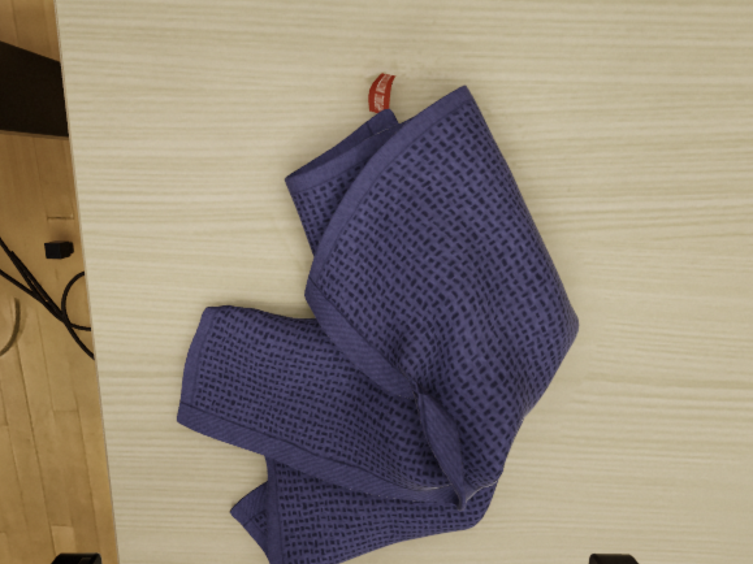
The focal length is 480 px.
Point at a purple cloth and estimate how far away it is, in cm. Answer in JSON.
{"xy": [402, 400], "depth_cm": 23.4}
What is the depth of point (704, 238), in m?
0.253
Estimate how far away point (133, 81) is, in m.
0.252
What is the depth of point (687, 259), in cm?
25.6
